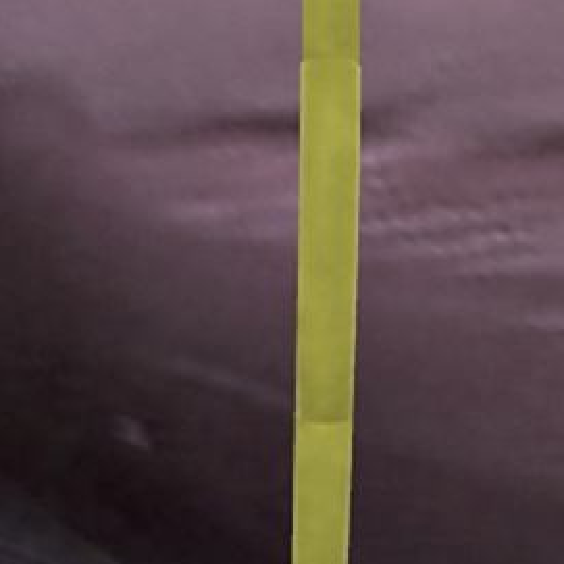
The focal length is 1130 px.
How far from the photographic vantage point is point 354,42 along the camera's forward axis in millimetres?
68

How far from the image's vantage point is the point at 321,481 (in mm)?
68

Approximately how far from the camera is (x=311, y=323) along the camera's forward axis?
6.7 cm

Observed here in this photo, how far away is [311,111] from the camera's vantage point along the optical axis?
0.067 meters
